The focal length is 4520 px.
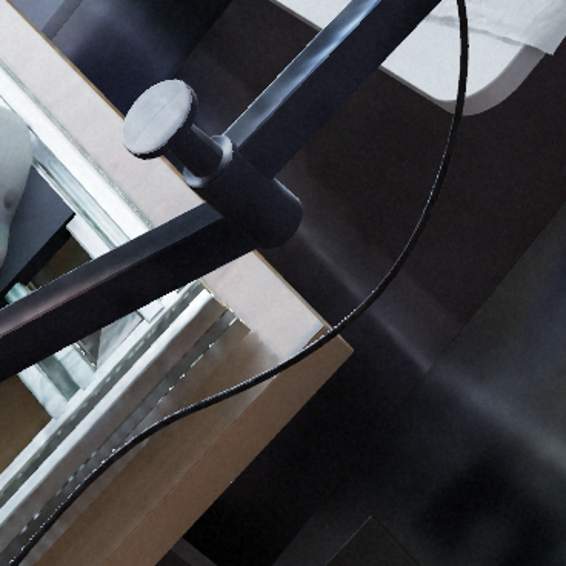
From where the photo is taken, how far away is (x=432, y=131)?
11.381ft

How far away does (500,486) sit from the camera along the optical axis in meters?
3.418

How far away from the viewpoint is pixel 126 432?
2486mm

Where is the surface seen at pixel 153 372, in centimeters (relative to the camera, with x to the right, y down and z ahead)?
(-7.1, 4.9, 246.8)

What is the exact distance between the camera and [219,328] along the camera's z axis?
97.78 inches

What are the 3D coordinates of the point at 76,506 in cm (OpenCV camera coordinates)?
(-11.4, 12.3, 248.4)

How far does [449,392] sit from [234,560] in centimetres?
21.3

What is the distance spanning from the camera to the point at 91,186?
2591mm

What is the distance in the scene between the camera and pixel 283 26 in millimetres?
3370

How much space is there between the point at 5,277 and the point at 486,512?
0.896 metres

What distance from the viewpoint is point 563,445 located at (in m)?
3.398

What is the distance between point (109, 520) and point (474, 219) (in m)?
1.082

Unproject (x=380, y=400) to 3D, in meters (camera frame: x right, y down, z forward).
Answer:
(0.076, 0.092, 3.534)

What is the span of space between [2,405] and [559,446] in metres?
0.882

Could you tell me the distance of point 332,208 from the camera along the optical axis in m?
3.449

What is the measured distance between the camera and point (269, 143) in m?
2.170
